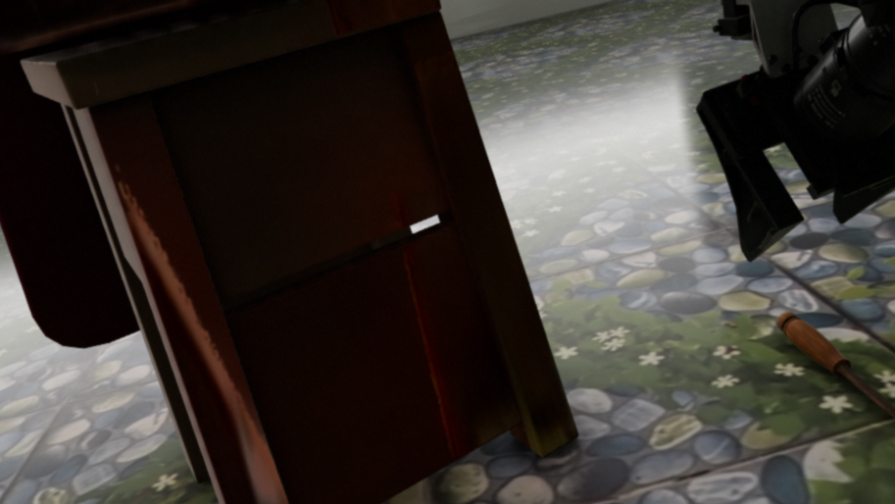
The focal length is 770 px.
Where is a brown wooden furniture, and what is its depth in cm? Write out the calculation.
Pixel: (273, 382)
Endpoints: (221, 11), (418, 482)
Span in pixels = sqrt((418 - 221)^2 + (482 - 11)^2) = 511 px
Actual span: about 33.1 cm
Depth = focal length * actual span / span in pixels = 770 * 33.1 / 511 = 49.9 cm
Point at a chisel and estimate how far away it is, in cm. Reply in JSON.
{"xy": [809, 333], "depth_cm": 64.1}
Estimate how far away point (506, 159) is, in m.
1.390
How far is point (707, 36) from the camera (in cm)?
206.9
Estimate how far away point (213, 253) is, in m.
0.446
